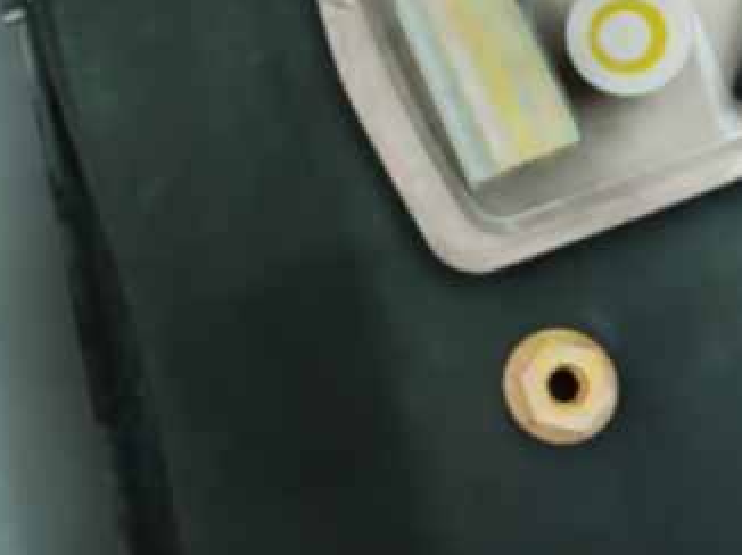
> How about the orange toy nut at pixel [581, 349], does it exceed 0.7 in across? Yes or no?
yes
